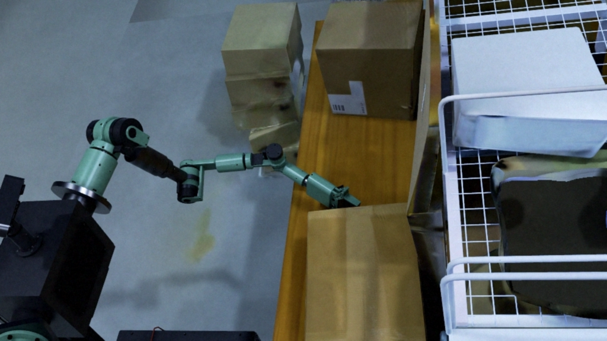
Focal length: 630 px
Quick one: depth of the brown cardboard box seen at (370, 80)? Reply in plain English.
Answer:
Looks like 224 centimetres.
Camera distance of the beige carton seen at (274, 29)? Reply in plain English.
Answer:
Maybe 316 centimetres.
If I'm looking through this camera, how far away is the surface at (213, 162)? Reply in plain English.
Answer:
I'd say 212 centimetres.
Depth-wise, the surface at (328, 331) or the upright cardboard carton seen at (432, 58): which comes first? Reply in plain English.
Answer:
Looks like the upright cardboard carton seen at (432, 58).
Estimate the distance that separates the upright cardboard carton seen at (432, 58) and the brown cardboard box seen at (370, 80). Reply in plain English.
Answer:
The distance is about 83 centimetres.
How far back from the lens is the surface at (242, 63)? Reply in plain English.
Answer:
Roughly 313 centimetres.
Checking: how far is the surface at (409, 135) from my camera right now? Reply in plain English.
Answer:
I'd say 230 centimetres.
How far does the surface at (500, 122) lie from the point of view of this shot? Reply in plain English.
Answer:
Approximately 129 centimetres.
